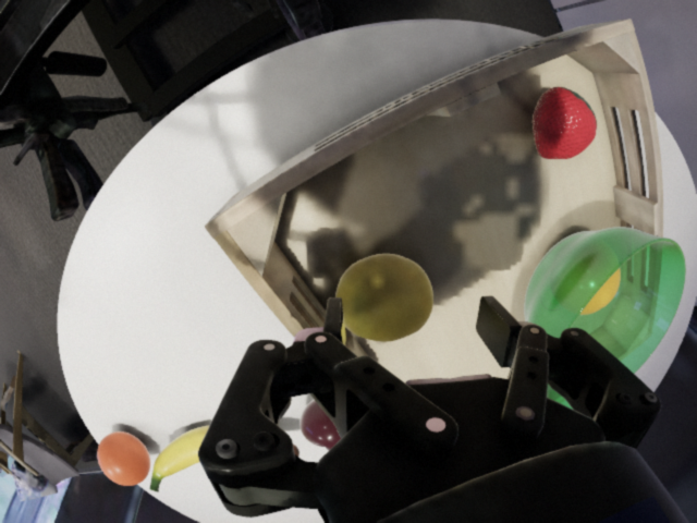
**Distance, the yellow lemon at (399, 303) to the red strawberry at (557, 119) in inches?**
Straight line: 5.6 in.

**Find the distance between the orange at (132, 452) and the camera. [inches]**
About 10.6 in.

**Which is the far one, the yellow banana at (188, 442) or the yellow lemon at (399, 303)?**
Looks like the yellow banana.

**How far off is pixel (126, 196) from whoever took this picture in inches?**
7.3 in, roughly.

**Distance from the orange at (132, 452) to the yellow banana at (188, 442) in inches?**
~3.8 in

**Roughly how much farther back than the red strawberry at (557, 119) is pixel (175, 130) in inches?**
Roughly 0.9 in.

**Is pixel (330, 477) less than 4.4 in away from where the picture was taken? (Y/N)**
Y

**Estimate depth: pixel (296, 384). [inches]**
Its depth is about 4.4 in.

